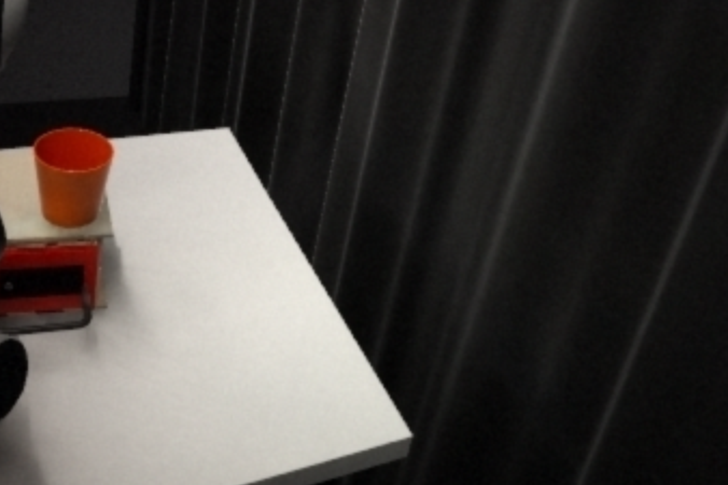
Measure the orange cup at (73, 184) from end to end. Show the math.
Real size: about 10.5 cm
Edges: (73, 129), (73, 228)
Size in pixels = 228 - 129 = 99 px
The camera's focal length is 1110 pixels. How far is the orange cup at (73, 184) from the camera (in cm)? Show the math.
Depth = focal length * real size / size in pixels = 1110 * 10.5 / 99 = 117.7 cm
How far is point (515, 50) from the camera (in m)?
1.361
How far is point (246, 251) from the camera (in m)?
1.387
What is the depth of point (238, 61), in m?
2.153
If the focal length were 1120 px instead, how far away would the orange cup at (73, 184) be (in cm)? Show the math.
Depth = focal length * real size / size in pixels = 1120 * 10.5 / 99 = 118.8 cm
